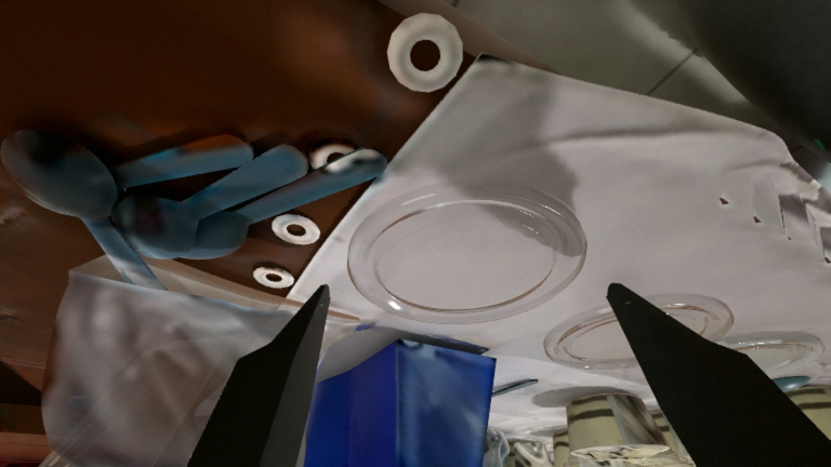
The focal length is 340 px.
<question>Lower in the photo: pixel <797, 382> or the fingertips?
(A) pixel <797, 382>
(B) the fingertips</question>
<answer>A</answer>
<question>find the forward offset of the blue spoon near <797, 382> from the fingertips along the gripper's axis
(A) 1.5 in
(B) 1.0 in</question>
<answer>A</answer>
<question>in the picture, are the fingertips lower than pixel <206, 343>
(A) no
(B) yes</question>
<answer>A</answer>
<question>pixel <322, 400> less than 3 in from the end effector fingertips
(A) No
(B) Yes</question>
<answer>A</answer>
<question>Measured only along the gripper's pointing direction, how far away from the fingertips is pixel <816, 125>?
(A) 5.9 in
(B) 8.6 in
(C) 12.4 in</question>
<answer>B</answer>
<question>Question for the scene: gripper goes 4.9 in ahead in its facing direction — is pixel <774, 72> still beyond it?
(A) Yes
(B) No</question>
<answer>A</answer>
